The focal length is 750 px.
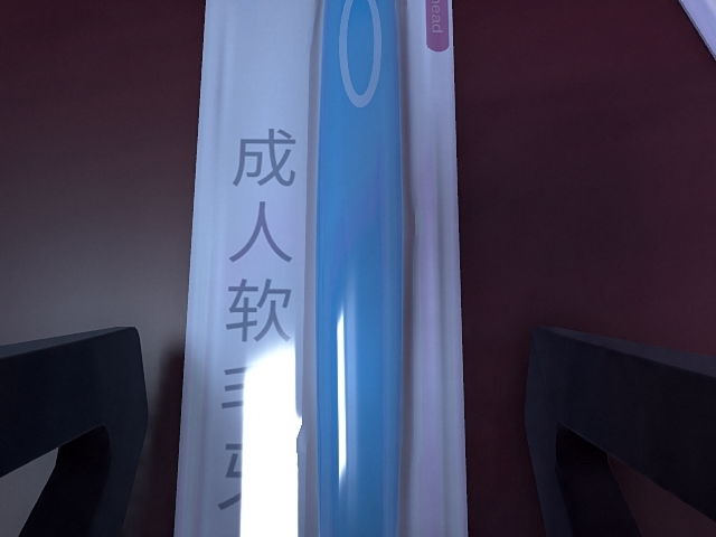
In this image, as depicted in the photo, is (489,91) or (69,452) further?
(489,91)

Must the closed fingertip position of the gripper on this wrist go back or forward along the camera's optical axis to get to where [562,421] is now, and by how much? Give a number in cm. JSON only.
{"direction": "back", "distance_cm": 1.7}

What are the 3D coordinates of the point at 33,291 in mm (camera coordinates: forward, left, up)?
(112, 49, -3)

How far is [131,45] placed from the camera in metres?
0.122

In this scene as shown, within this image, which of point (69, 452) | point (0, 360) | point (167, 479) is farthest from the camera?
point (167, 479)

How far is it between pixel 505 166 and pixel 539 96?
1.3 centimetres

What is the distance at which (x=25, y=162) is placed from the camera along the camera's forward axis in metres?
0.117

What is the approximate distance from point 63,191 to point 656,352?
0.294 ft

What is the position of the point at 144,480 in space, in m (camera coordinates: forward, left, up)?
(0.105, 0.030, -0.030)

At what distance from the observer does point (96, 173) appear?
116 millimetres

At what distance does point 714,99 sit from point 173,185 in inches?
3.44

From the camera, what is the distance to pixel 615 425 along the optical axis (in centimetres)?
6.6

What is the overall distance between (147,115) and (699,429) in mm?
95

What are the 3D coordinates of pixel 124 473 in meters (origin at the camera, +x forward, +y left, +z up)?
(0.089, 0.028, -0.025)

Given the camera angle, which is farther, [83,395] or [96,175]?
[96,175]

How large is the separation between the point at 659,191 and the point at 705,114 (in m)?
0.016

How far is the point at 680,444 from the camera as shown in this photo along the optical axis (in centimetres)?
5.4

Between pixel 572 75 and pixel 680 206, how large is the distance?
0.027m

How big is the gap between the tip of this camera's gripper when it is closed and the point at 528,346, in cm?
3.1

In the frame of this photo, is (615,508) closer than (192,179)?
Yes

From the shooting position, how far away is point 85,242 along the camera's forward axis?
4.47 inches

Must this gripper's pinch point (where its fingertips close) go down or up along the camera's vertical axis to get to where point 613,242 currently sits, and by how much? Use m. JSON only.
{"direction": "up", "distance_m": 0.018}

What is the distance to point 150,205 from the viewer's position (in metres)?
0.115

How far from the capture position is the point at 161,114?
119 mm

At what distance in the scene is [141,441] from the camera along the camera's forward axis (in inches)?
3.79

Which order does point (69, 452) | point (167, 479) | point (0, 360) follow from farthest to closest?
point (167, 479) > point (69, 452) > point (0, 360)

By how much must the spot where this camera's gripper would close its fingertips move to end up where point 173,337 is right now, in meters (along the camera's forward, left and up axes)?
(0.012, 0.024, 0.004)
